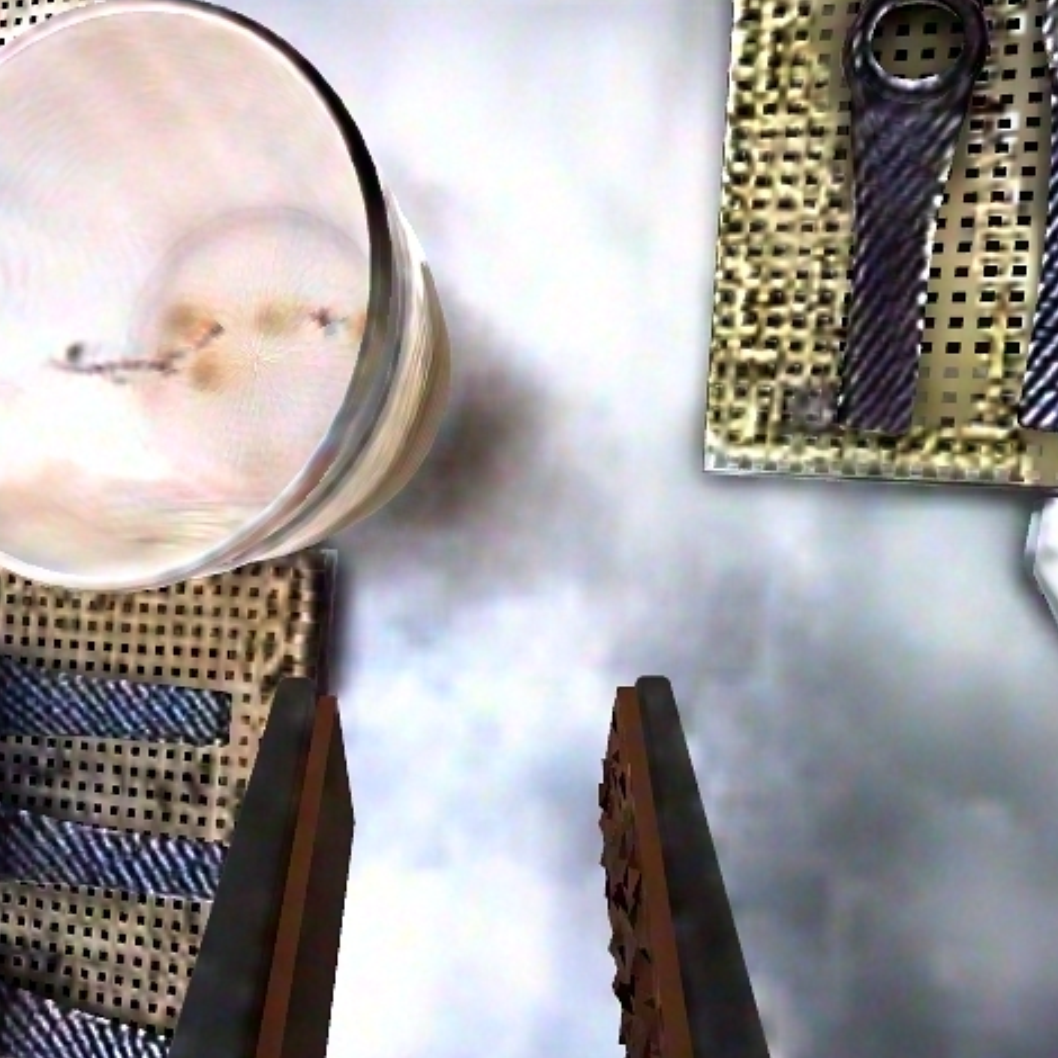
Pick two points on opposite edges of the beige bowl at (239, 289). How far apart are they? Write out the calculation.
True span ≈ 14.6 cm
Edges: (71, 9), (186, 580)
Span in pixels = √((186 - 71)² + (580 - 9)²) = 582 px
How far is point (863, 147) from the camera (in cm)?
27.8
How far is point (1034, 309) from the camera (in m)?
0.272
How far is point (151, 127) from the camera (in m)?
0.284
